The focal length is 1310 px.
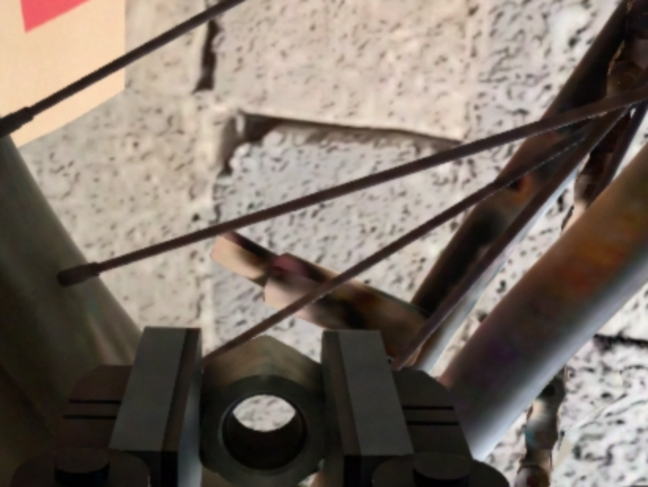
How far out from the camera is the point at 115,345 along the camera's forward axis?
11.04 inches

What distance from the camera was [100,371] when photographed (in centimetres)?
15.1

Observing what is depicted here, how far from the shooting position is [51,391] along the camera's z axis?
26.9 cm

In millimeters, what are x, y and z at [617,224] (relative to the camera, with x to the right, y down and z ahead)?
(41, -3, 188)

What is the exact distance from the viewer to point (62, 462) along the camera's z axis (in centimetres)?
11.4

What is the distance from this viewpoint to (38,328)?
268mm

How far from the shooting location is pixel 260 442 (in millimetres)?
158

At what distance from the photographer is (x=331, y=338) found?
0.15 meters

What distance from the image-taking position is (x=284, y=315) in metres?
0.28

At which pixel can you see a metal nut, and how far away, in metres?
(235, 457), 0.152 metres

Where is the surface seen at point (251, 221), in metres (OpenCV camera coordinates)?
(-0.014, -0.004, 0.248)
